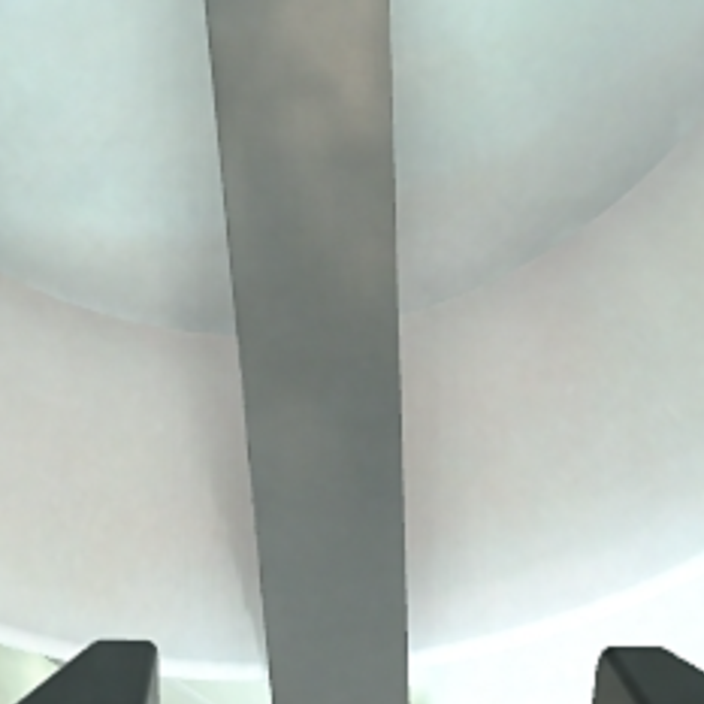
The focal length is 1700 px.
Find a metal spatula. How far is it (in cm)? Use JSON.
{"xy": [306, 282], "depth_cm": 16.3}
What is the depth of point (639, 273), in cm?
18.0
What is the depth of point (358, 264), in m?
0.164
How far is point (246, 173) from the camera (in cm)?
16.2
